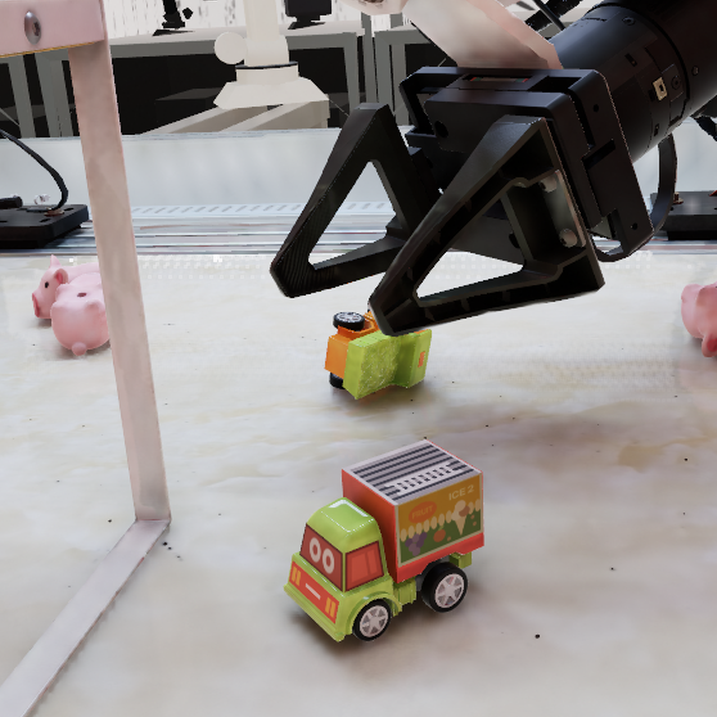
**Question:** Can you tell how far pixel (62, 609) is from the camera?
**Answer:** 29.3cm

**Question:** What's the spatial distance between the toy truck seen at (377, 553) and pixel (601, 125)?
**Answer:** 15.7cm

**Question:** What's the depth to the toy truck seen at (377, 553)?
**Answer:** 26.4cm

